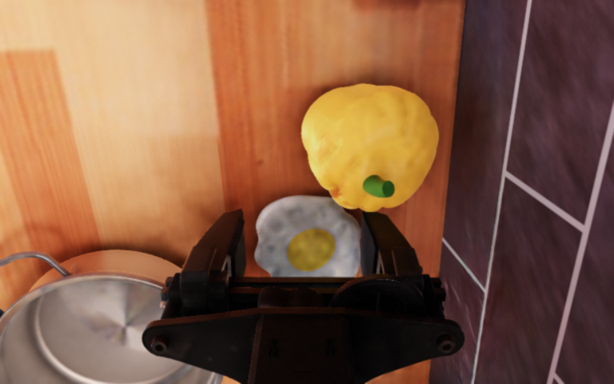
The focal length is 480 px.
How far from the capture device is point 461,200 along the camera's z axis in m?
0.223

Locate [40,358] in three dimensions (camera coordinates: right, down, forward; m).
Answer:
(-0.130, 0.081, 0.234)

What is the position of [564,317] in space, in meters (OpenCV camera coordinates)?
(0.084, 0.041, 0.157)

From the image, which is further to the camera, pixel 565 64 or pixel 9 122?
pixel 9 122

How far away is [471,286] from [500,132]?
76 millimetres

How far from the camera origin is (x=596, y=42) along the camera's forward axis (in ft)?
0.431

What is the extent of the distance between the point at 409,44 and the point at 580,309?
121 millimetres

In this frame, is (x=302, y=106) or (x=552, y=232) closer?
(x=552, y=232)

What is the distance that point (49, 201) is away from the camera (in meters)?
0.208

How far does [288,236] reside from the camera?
22.6cm

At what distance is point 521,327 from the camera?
183mm

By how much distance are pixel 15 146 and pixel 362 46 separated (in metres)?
0.149

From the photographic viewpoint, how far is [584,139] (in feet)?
0.459

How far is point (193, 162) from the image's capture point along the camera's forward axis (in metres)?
0.211

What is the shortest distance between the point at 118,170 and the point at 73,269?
0.045 metres

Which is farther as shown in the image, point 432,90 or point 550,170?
point 432,90

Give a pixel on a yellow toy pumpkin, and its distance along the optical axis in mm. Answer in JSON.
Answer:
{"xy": [380, 138], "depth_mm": 175}

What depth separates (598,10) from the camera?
13.0cm
